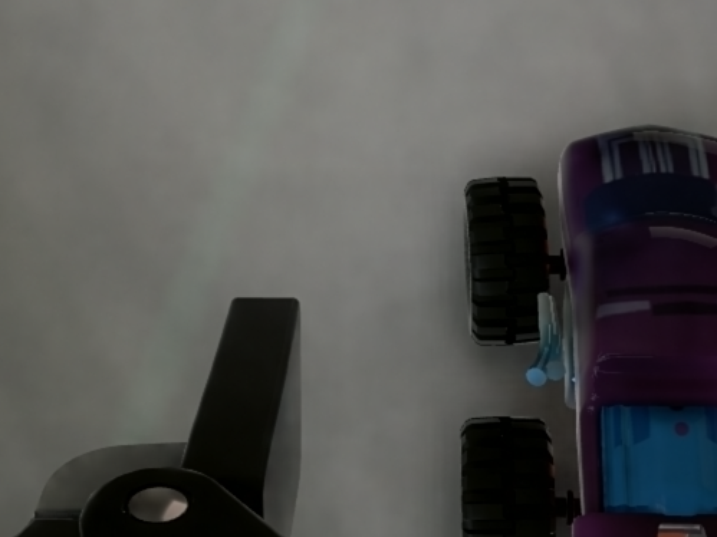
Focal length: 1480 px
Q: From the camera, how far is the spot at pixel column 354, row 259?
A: 24.9 cm.
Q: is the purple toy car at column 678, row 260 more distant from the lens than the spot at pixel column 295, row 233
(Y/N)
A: N.
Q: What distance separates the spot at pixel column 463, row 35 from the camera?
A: 26.9 cm.
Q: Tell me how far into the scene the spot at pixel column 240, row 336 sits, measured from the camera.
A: 14.3 cm.
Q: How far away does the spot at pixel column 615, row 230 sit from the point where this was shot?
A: 19.5 cm.
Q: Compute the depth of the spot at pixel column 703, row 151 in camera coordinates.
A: 20.4 cm.
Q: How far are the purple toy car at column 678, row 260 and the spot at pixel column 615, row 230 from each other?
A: 1.0 cm.
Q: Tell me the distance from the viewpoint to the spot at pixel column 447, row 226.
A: 25.1 cm.
